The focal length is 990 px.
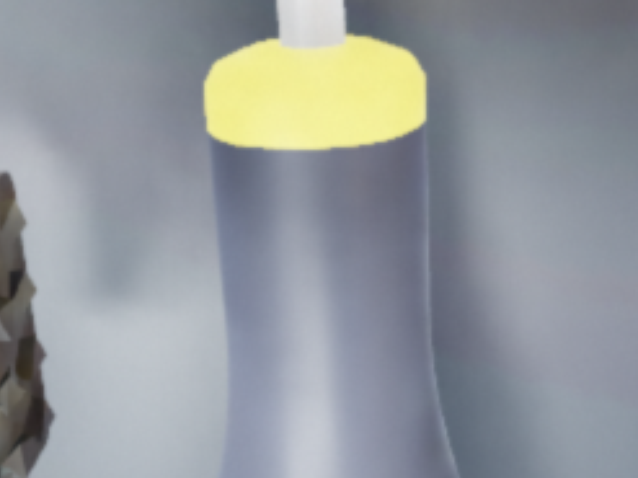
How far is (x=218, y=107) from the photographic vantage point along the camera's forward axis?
6.6cm

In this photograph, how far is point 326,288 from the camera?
67 millimetres

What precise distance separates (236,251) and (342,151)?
11 millimetres

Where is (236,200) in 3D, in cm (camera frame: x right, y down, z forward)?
(-0.6, -0.3, 6.7)

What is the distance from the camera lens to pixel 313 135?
6.3 centimetres

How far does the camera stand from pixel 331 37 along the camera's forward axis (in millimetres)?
67

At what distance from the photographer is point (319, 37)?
67mm

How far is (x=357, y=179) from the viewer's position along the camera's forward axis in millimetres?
65

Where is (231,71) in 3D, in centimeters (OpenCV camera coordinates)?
(-0.6, -1.1, 6.6)

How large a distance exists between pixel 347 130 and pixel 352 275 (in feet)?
0.03

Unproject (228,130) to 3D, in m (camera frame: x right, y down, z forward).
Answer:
(-0.006, -0.007, 0.066)

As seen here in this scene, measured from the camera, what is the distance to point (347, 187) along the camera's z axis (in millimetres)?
65

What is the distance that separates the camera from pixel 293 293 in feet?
0.22

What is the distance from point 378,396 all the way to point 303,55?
0.96 inches

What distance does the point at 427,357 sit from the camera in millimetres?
74
